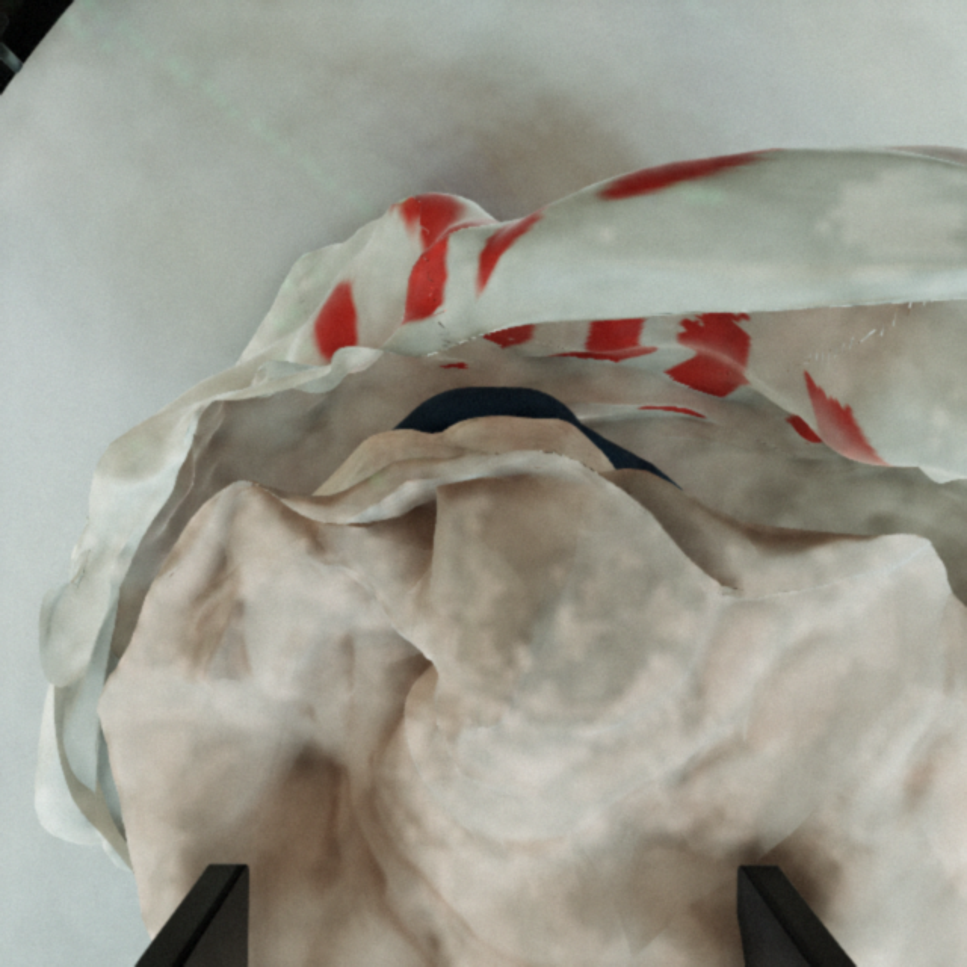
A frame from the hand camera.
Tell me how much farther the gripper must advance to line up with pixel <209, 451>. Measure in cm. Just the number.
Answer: 10.7
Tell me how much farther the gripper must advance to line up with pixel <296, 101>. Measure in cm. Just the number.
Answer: 14.0
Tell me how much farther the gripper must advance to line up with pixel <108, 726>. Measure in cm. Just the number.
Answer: 0.8
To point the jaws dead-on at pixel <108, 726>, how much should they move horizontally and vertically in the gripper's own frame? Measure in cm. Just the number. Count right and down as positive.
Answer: (-7.9, -2.6)
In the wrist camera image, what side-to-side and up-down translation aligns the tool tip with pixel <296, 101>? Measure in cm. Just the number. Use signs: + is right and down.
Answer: (-7.7, -22.9)
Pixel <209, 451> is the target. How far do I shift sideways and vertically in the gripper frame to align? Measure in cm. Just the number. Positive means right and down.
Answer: (-9.9, -8.7)
